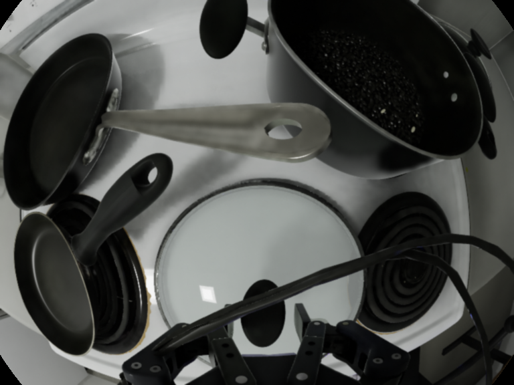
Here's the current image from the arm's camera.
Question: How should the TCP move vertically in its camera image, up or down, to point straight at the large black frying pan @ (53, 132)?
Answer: up

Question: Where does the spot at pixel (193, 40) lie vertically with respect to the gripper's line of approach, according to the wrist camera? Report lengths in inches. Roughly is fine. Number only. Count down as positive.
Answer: -13

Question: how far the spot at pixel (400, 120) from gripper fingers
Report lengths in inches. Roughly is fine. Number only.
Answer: 10

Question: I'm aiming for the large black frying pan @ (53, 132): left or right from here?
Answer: left

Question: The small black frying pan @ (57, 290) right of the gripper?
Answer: nope

